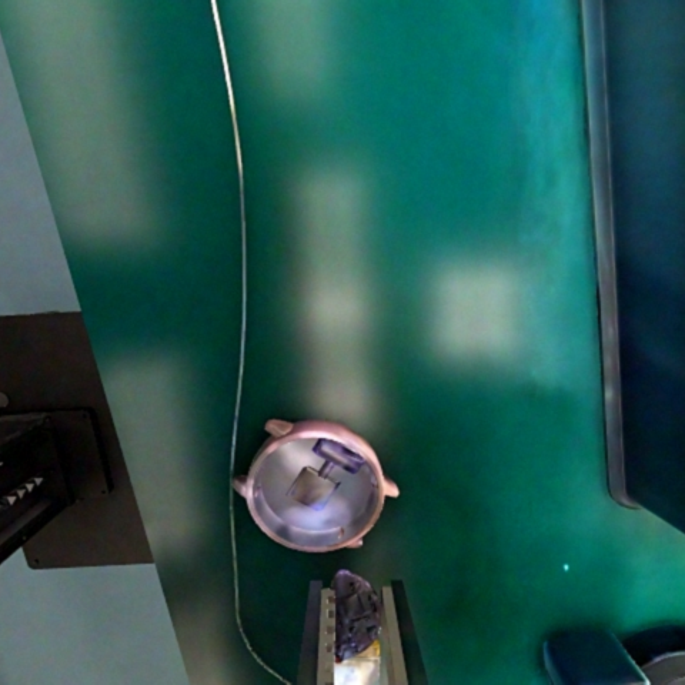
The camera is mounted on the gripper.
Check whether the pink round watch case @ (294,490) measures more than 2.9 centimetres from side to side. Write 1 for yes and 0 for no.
1
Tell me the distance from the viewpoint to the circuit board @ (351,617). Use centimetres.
The camera is 10 centimetres from the circuit board @ (351,617).
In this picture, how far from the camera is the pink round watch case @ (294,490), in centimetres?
Looks like 10 centimetres.
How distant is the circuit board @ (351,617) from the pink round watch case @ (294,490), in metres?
I get 0.04 metres.
